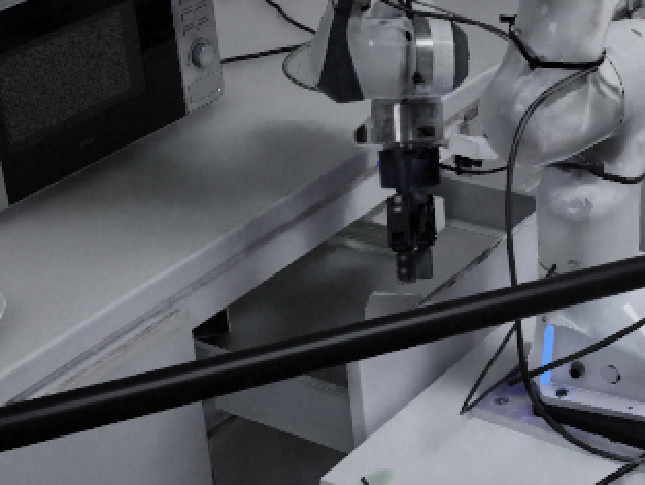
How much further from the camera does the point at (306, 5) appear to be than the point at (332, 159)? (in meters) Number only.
0.6

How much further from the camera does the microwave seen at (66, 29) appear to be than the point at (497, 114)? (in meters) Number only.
0.4

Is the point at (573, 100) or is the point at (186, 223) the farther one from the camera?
point at (186, 223)

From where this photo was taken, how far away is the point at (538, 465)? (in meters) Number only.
1.7

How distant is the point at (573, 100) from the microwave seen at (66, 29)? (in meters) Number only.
0.7

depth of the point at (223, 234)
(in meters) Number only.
1.9

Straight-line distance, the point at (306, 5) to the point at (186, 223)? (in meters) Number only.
0.8

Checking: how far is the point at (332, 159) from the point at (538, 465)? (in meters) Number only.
0.5

